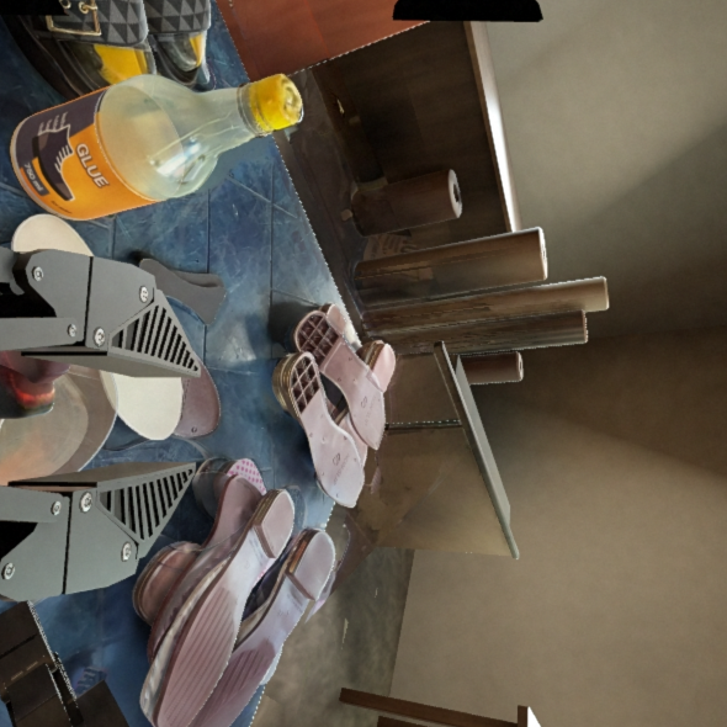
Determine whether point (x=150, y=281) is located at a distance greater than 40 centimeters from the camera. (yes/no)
No
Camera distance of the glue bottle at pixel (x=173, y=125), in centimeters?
35.6 centimeters
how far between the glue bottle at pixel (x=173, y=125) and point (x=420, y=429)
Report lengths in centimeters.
147.5 centimeters
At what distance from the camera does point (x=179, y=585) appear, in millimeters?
467 millimeters
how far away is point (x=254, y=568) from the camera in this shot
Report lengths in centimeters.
56.1 centimeters
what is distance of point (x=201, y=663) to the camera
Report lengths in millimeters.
474 millimeters
